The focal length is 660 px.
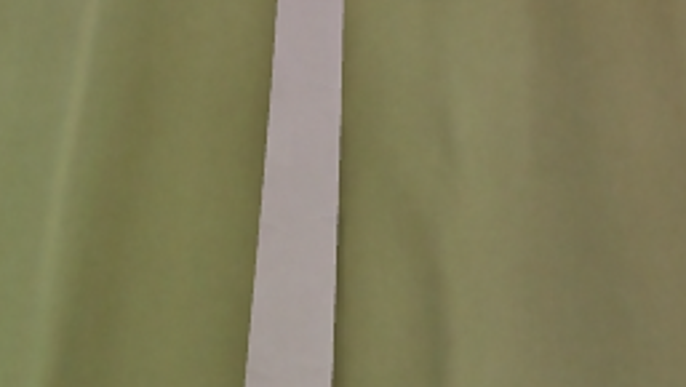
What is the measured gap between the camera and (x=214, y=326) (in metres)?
0.124

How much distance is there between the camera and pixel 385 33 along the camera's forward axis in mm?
130

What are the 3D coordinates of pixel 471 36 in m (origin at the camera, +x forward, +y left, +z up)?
(0.123, -0.025, 0.031)

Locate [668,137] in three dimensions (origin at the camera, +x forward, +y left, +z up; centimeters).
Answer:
(10.3, -5.5, 0.9)

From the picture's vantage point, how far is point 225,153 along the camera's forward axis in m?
0.135

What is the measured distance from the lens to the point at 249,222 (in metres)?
0.128

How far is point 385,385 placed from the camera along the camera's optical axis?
10.9 cm

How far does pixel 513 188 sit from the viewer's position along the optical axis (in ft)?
0.363

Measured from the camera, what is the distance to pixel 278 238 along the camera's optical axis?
0.400 feet

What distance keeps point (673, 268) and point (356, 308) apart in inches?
2.06

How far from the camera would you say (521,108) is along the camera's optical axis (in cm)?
11.5

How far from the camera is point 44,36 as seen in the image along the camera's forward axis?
6.49 inches

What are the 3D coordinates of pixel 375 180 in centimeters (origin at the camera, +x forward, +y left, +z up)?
(12.1, -0.7, 0.3)
